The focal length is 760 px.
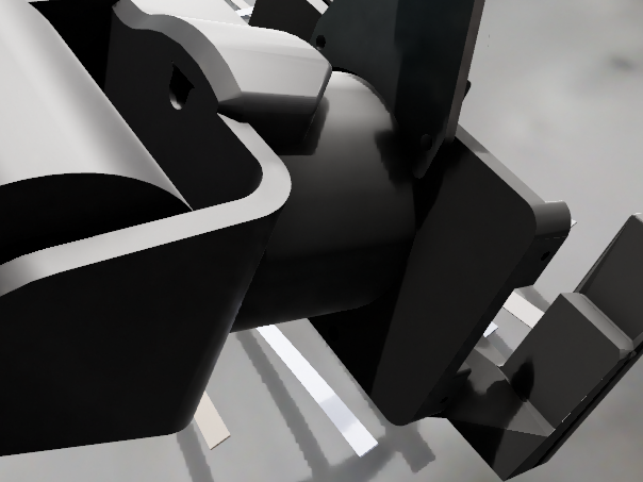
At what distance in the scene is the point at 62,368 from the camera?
0.372ft

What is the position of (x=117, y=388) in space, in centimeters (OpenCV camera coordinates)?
(-3.3, 2.4, 12.4)

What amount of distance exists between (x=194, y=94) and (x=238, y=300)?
1.47 inches

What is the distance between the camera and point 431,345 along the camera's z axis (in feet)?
0.544

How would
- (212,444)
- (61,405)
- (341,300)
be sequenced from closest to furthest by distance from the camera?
(61,405)
(341,300)
(212,444)

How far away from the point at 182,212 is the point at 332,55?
7.4 centimetres

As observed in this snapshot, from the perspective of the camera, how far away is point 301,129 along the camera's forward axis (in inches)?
5.61

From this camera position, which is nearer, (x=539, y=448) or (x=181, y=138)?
(x=181, y=138)

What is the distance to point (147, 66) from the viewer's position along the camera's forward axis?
5.83 inches

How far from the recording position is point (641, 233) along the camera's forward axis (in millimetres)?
157

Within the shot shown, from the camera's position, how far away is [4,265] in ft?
0.331

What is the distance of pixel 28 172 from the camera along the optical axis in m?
0.100

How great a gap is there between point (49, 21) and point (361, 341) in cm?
9.5

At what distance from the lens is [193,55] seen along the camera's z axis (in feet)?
0.448

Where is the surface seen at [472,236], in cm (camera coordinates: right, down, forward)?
(3.1, -0.1, 15.5)

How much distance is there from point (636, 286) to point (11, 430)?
0.123 meters

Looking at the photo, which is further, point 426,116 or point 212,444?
point 212,444

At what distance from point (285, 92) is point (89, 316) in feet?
0.176

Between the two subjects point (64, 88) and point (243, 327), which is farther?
point (243, 327)

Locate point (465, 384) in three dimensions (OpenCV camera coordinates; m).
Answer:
(0.035, 0.035, 0.181)

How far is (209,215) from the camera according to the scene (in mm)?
114

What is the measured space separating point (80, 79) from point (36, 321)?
45mm

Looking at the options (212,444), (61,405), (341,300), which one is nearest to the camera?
(61,405)
